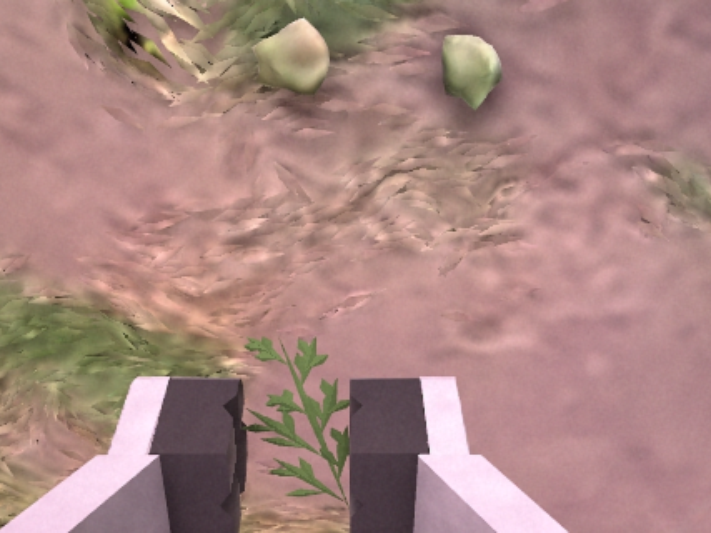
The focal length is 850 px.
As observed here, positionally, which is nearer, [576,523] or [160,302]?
[160,302]

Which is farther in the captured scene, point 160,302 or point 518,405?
point 518,405

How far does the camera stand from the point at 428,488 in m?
0.102

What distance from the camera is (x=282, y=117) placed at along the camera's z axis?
16.5 centimetres

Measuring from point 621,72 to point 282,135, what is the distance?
0.068 m

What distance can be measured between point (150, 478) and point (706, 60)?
130 mm

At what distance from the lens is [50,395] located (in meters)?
0.199

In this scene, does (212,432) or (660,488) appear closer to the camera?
(212,432)

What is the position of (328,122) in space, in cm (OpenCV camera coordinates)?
(-0.5, -2.8, 16.6)

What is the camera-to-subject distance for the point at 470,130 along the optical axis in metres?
0.171

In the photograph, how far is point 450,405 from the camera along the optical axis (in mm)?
110

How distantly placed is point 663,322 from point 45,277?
0.140 meters

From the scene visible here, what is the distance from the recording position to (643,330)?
198 millimetres

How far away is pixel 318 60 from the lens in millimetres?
153

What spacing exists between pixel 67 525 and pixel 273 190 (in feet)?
0.319

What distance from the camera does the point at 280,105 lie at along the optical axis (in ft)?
0.541

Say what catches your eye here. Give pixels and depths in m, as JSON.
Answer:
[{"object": "small green sprig", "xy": [327, 388], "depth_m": 0.117}]

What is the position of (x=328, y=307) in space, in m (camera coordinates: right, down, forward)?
(-0.006, 0.009, 0.188)
